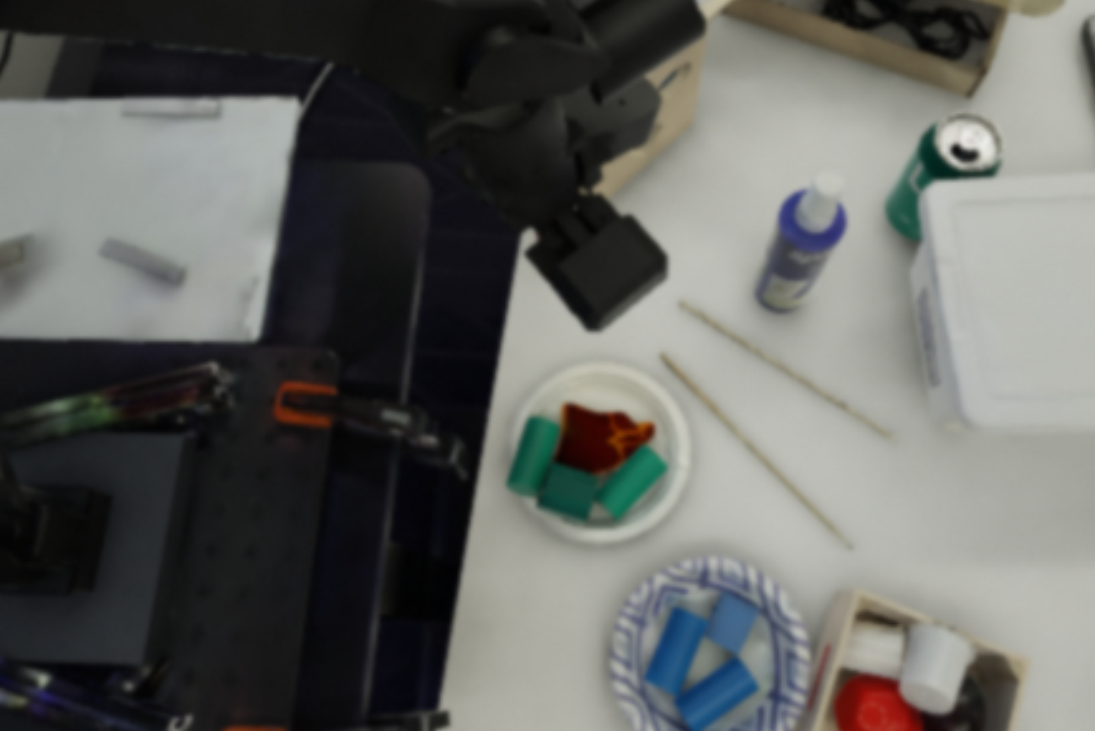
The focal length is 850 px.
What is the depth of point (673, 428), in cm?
71.1
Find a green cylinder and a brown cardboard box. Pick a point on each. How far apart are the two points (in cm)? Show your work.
Green cylinder: pixel (542, 443), depth ≈ 68.7 cm
Brown cardboard box: pixel (891, 49), depth ≈ 80.6 cm
Difference in the image plane ≈ 48.6 cm
Depth difference = 80.6 - 68.7 = 11.9 cm
Distance = sqrt(difference in the image plane^2 + depth difference^2) = sqrt(48.6^2 + 11.9^2) = 50.0 cm
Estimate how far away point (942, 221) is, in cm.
64.8
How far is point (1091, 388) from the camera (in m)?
0.607
